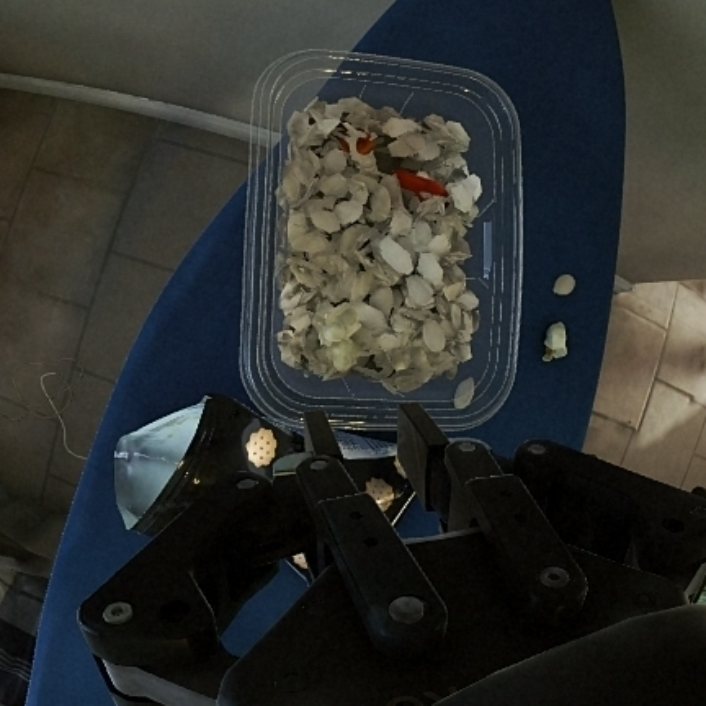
Is the spot at <87, 129> farther from the camera than the pumpkin seeds at pixel <347, 196>, or is it the other way around? -> the spot at <87, 129>
I want to know how far the pumpkin seeds at pixel <347, 196> is from the spot at <139, 159>. -> about 1082 mm
am i right that the spot at <670, 35> is further from camera than the spot at <139, 159>
(yes/no) -> no
depth of the spot at <402, 559> -> about 80 mm
Now find how far the spot at <304, 546> is from the spot at <87, 129>. -> about 1339 mm
Give me the depth of the spot at <401, 422>. -> about 166 mm
Distance, the spot at <670, 35> to the spot at <401, 422>? -> about 506 mm
